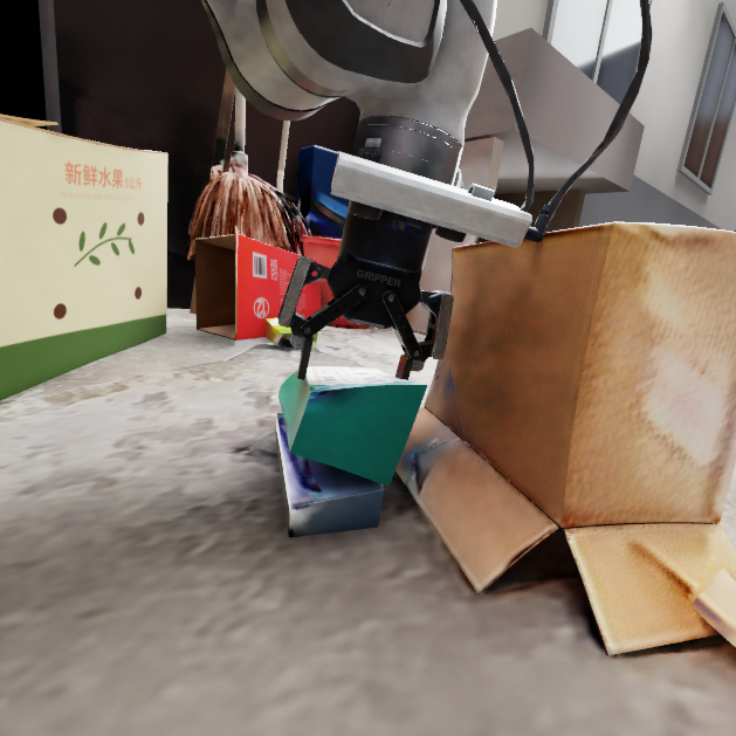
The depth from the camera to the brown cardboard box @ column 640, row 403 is 0.268 meters.
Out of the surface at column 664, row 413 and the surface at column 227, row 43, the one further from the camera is the surface at column 227, row 43.
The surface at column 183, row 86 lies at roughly 1.115 meters from the camera.
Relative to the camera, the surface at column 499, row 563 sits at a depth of 0.282 meters.
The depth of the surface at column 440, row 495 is 0.345 meters.
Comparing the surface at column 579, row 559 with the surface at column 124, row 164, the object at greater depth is the surface at column 124, row 164.
